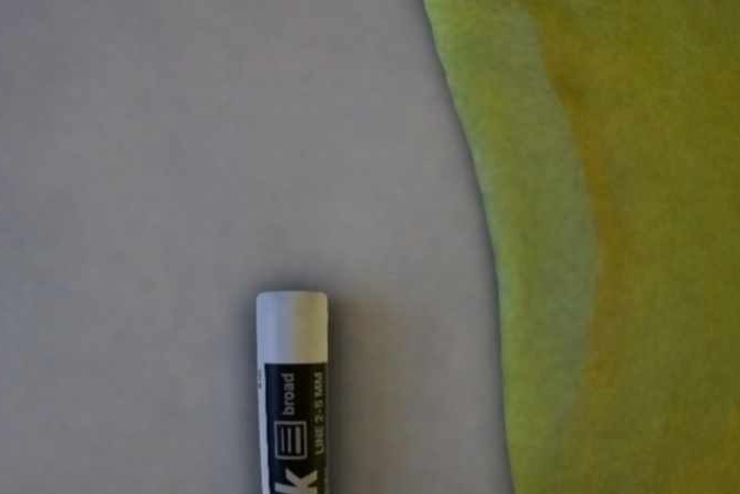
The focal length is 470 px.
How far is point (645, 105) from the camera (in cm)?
12.7
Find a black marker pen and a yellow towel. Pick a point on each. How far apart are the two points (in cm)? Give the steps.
Black marker pen: pixel (307, 486), depth ≈ 11.2 cm
Yellow towel: pixel (704, 208), depth ≈ 12.6 cm
Gap across the image ≈ 15.3 cm
Depth gap = 12.6 - 11.2 = 1.4 cm
Distance = √(gap across the image² + depth gap²) = √(15.3² + 1.4²) = 15.4 cm
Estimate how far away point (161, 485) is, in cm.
12.8
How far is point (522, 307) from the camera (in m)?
0.125
